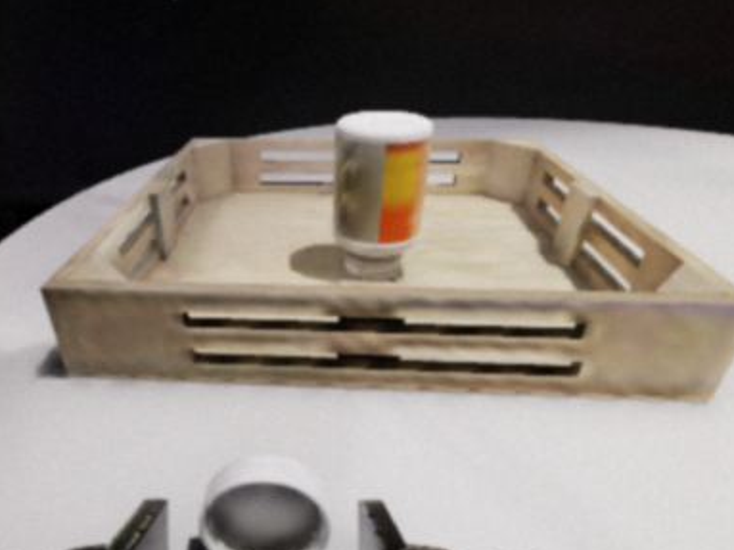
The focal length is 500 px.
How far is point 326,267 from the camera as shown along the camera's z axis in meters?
0.34

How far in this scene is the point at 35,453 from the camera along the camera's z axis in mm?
182

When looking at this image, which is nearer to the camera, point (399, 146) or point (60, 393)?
point (60, 393)

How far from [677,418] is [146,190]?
0.31m

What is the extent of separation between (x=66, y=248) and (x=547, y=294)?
0.33 meters

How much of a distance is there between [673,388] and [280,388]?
174 millimetres

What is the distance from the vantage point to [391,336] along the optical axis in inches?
8.74

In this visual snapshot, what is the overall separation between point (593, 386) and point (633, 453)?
0.03 m

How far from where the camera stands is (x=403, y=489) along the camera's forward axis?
0.19 metres

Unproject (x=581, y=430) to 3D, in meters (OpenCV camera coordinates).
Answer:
(0.088, 0.067, 0.226)

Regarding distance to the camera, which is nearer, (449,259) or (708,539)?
(708,539)

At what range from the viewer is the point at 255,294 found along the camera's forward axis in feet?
0.68

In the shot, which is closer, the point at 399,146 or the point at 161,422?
the point at 161,422

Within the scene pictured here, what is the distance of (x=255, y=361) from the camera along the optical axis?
0.749 ft

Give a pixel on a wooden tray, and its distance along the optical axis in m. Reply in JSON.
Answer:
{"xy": [242, 278], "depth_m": 0.320}

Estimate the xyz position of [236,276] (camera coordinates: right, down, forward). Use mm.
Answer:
(-88, 1, 322)

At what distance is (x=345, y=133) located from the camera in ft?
0.93

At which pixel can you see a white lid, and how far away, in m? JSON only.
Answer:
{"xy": [263, 495], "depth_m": 0.149}

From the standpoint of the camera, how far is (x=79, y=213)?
414mm
